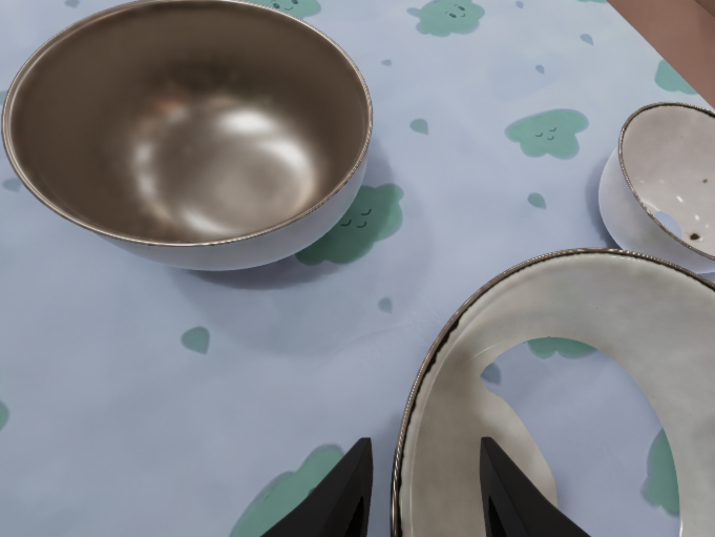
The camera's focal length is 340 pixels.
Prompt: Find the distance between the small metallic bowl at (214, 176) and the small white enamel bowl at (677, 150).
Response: 0.283m

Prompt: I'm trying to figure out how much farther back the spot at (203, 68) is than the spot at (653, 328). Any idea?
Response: 0.072m

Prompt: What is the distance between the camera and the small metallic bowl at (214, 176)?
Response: 0.207m

